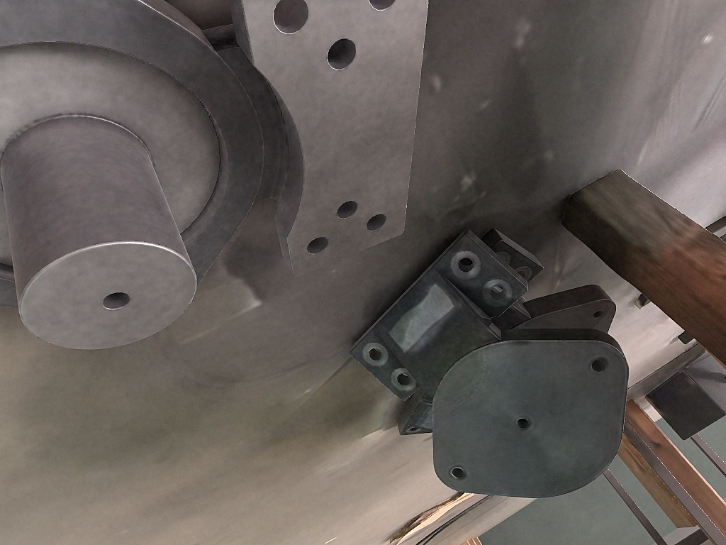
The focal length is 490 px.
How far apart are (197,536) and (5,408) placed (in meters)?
0.44

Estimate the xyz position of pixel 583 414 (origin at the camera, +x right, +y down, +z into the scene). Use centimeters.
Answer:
(16.0, 10.3, 35.7)

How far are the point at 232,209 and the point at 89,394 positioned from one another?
0.17 metres

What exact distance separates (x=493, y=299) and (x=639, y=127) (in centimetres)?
18.4

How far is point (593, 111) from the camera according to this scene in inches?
13.57

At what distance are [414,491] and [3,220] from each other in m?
1.19

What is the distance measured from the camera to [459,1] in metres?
0.23

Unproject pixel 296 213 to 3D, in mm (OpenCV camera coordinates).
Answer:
(-29, -25, 214)

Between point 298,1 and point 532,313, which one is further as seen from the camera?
point 532,313

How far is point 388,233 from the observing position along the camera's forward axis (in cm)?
25.6

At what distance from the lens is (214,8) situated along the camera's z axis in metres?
0.18

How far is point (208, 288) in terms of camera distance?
0.29 meters

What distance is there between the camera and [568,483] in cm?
37.6

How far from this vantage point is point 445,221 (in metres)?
0.36

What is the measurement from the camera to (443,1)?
0.723 feet

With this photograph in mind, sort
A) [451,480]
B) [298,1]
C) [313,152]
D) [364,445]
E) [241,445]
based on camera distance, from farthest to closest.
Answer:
[364,445] > [241,445] > [451,480] > [313,152] > [298,1]

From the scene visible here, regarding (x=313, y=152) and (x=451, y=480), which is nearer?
(x=313, y=152)
